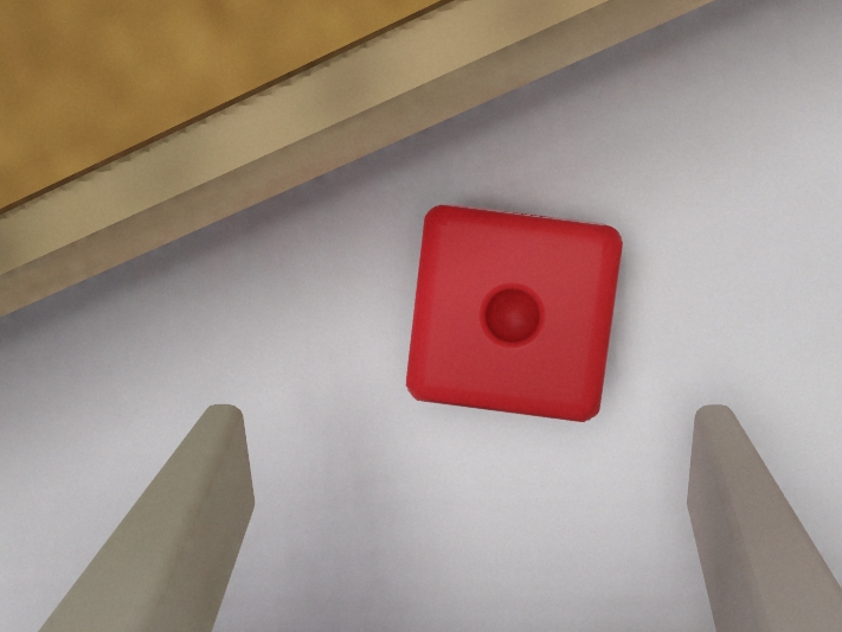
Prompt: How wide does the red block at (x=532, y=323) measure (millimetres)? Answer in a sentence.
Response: The true width of the red block at (x=532, y=323) is 33 mm.

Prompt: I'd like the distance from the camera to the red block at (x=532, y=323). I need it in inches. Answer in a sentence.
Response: The camera sees the red block at (x=532, y=323) at a depth of 7.1 in.

